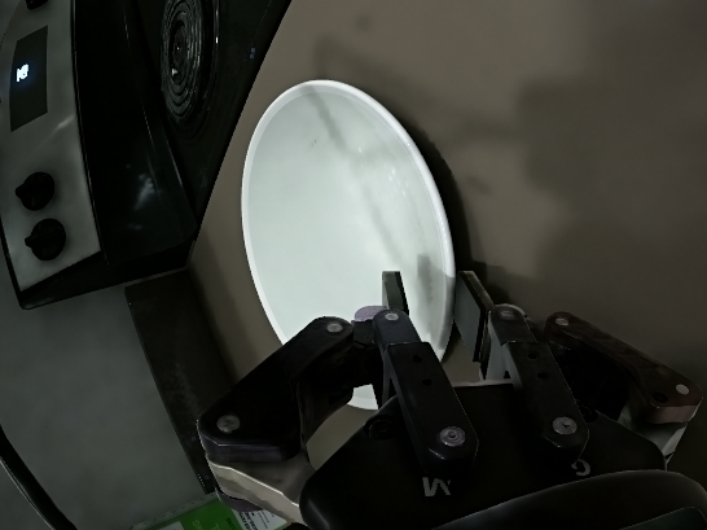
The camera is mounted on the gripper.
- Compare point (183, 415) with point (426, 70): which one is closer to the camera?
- Point (426, 70)
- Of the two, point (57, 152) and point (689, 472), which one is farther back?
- Point (57, 152)
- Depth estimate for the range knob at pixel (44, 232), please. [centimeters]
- 38.3 cm
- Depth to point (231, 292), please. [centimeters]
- 44.5 cm
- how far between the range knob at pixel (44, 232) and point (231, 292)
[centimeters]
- 24.6 cm
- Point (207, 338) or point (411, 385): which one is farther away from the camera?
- Point (207, 338)
